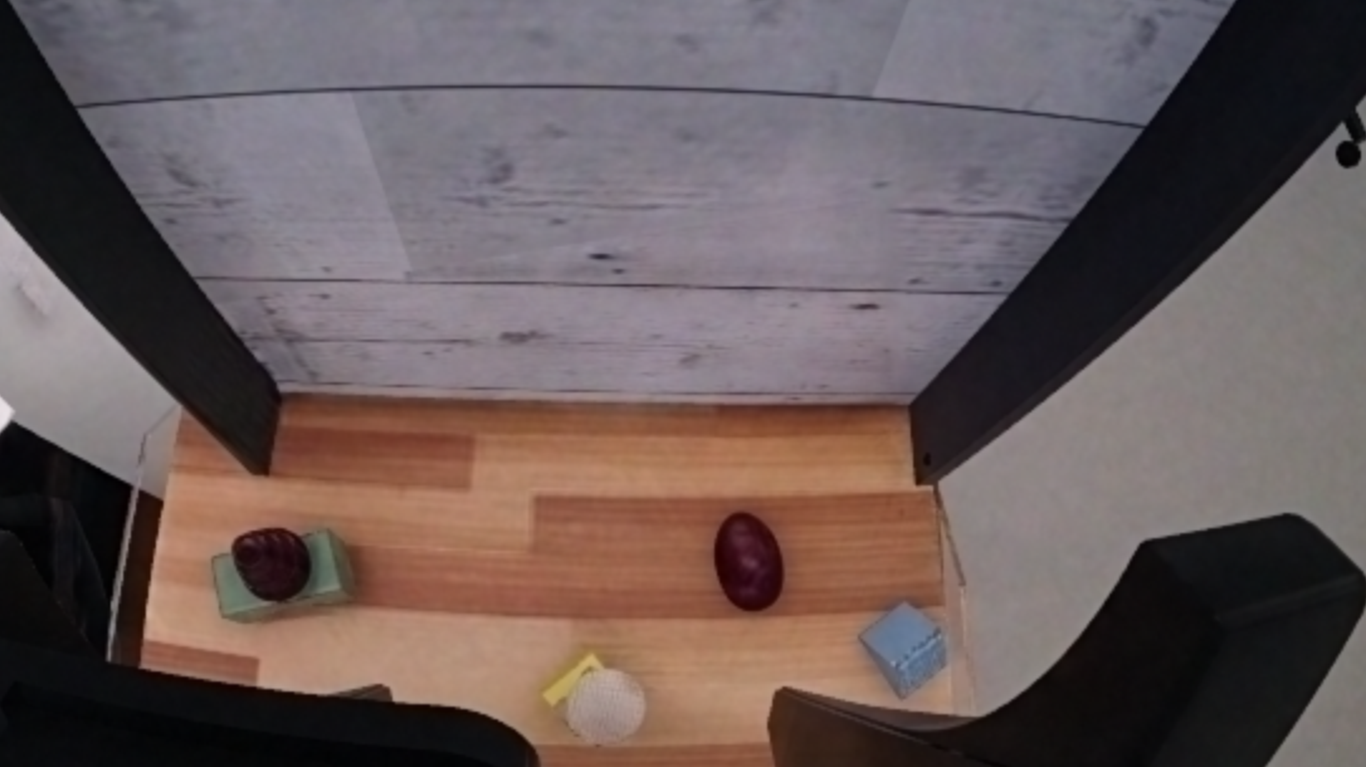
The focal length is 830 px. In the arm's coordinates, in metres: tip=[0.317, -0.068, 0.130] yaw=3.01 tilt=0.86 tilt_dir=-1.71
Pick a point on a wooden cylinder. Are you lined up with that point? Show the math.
Wooden cylinder: pixel (607, 700)
Going straight down, the gripper lands at: (582, 706)
Offset right in the image ≈ 0.009 m
Offset up in the image ≈ 0.002 m
Image right, in the arm's axes = (cos(yaw), sin(yaw)) = (cos(3.01), sin(3.01)) = (-0.991, 0.131)
Image up, in the arm's axes = (-sin(yaw), cos(yaw)) = (-0.131, -0.991)
Move = offset right * image right + offset up * image up = 0.009 * (-0.991, 0.131) + 0.002 * (-0.131, -0.991) = (-0.009, -0.001) m
Target = tip + move = (0.317, -0.068) + (-0.009, -0.001) = (0.308, -0.069) m
Length of the move = sqrt((-0.009)^2 + (-0.001)^2) = 0.009 m
Lined up (within 0.02 m)? 0.009 < 0.02, so yes
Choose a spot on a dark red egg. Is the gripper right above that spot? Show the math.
Dark red egg: pixel (745, 541)
Going straight down, the gripper lands at: (582, 706)
Offset right in the image ≈ 0.074 m
Offset up in the image ≈ 0.073 m
Image right, in the arm's axes = (cos(yaw), sin(yaw)) = (cos(3.01), sin(3.01)) = (-0.991, 0.131)
Image up, in the arm's axes = (-sin(yaw), cos(yaw)) = (-0.131, -0.991)
Move = offset right * image right + offset up * image up = 0.074 * (-0.991, 0.131) + 0.073 * (-0.131, -0.991) = (-0.083, -0.063) m
Target = tip + move = (0.317, -0.068) + (-0.083, -0.063) = (0.234, -0.131) m
Length of the move = sqrt((-0.083)^2 + (-0.063)^2) = 0.104 m
Lined up (within 0.02 m)? 0.104 >= 0.02, so no
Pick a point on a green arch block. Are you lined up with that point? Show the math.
Green arch block: pixel (320, 589)
Going straight down, the gripper lands at: (582, 706)
Offset right in the image ≈ -0.116 m
Offset up in the image ≈ 0.046 m
Image right, in the arm's axes = (cos(yaw), sin(yaw)) = (cos(3.01), sin(3.01)) = (-0.991, 0.131)
Image up, in the arm's axes = (-sin(yaw), cos(yaw)) = (-0.131, -0.991)
Move = offset right * image right + offset up * image up = -0.116 * (-0.991, 0.131) + 0.046 * (-0.131, -0.991) = (0.109, -0.061) m
Target = tip + move = (0.317, -0.068) + (0.109, -0.061) = (0.426, -0.129) m
Length of the move = sqrt(0.109^2 + (-0.061)^2) = 0.125 m
Lined up (within 0.02 m)? 0.125 >= 0.02, so no
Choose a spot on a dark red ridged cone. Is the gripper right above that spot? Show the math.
Dark red ridged cone: pixel (280, 564)
Going straight down, the gripper lands at: (582, 706)
Offset right in the image ≈ -0.126 m
Offset up in the image ≈ 0.052 m
Image right, in the arm's axes = (cos(yaw), sin(yaw)) = (cos(3.01), sin(3.01)) = (-0.991, 0.131)
Image up, in the arm's axes = (-sin(yaw), cos(yaw)) = (-0.131, -0.991)
Move = offset right * image right + offset up * image up = -0.126 * (-0.991, 0.131) + 0.052 * (-0.131, -0.991) = (0.118, -0.068) m
Target = tip + move = (0.317, -0.068) + (0.118, -0.068) = (0.435, -0.136) m
Length of the move = sqrt(0.118^2 + (-0.068)^2) = 0.136 m
Lined up (within 0.02 m)? 0.136 >= 0.02, so no
